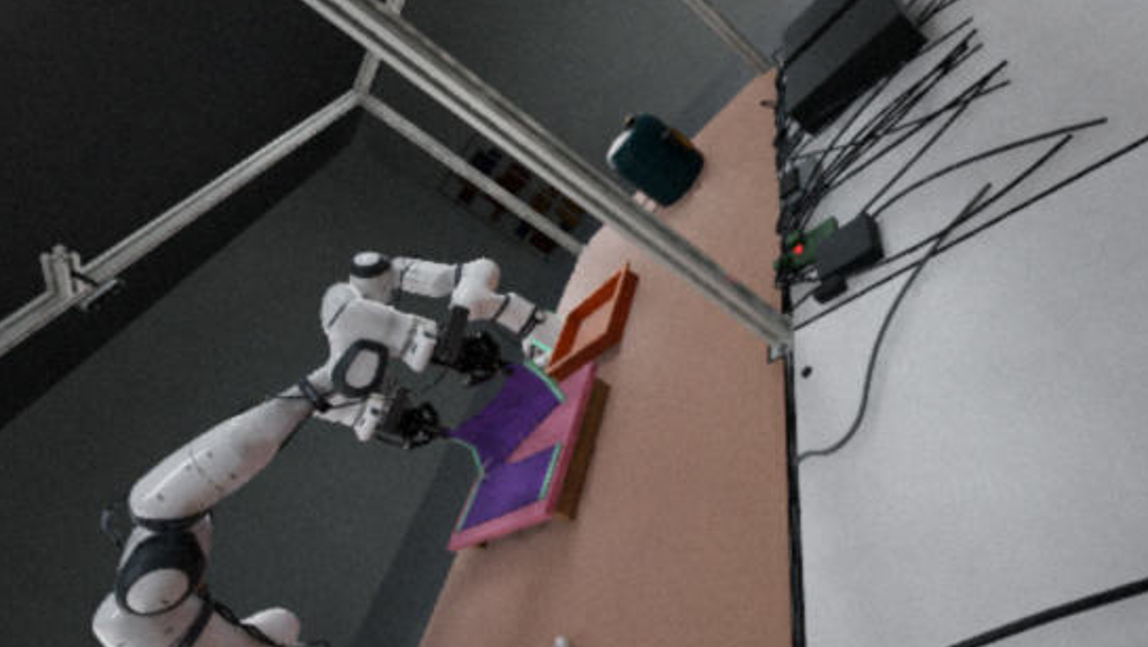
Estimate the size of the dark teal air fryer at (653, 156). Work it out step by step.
Actual size ~ 27.4 cm
Edge pixels: (621, 132), (691, 185)
Apparent size = sqrt((691 - 621)**2 + (185 - 132)**2) = 88 px
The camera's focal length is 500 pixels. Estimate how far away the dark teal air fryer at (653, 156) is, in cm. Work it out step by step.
Distance = focal length * actual size / apparent size = 500 * 27.4 / 88 = 155.7 cm
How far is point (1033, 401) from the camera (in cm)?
47.0
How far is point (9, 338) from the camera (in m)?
1.06
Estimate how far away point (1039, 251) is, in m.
0.55
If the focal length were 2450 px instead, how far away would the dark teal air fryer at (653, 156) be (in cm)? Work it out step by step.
Distance = focal length * actual size / apparent size = 2450 * 27.4 / 88 = 762.8 cm
